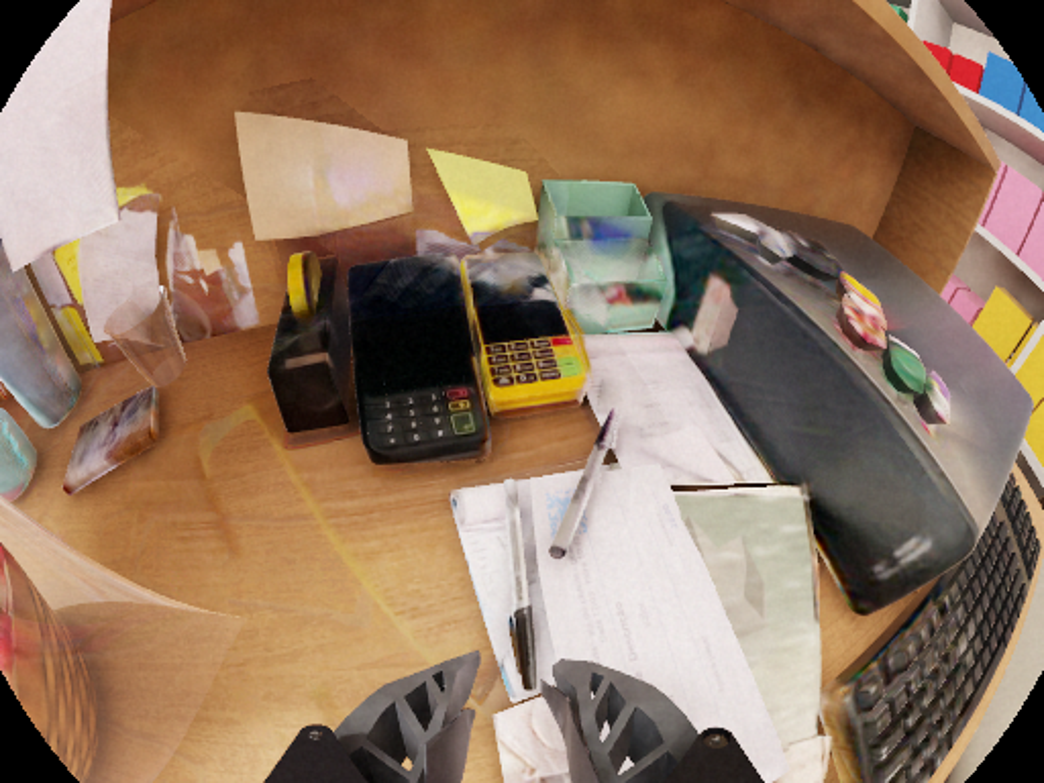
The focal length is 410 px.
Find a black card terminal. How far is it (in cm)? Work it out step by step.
Position in the image: (421, 298)
Endpoints: (353, 369), (474, 354)
Size in the image = √((474 − 353)² + (369 − 354)²) = 122 px
Actual size ≈ 7.9 cm
Depth = focal length × actual size / size in the image = 410 × 7.9 / 122 = 26.5 cm
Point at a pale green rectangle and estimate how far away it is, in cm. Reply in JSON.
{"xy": [777, 551], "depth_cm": 18.9}
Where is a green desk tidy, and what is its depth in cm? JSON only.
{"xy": [590, 233], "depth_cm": 31.6}
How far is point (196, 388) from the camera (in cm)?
26.6
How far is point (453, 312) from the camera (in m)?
0.273
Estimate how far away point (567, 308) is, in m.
0.313
